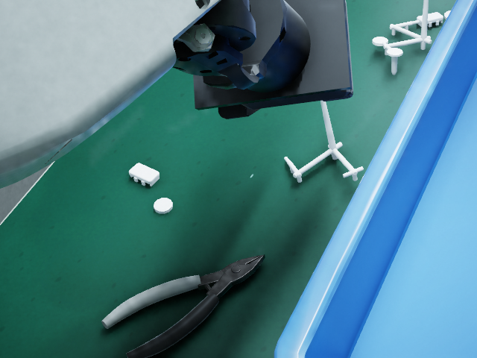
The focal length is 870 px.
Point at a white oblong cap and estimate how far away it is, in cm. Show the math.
Pixel: (149, 173)
Endpoints: (131, 168), (156, 181)
Size in the image = √((156 - 131)² + (181 - 168)²) = 28 px
Actual size ≈ 2.4 cm
Depth = focal length · actual size / size in the image = 870 · 2.4 / 28 = 74.6 cm
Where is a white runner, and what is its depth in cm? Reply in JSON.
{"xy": [337, 155], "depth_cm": 69.3}
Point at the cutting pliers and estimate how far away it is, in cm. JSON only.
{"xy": [159, 291], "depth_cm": 61.2}
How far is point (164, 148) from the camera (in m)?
0.736
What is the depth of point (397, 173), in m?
0.591
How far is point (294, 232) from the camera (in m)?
0.656
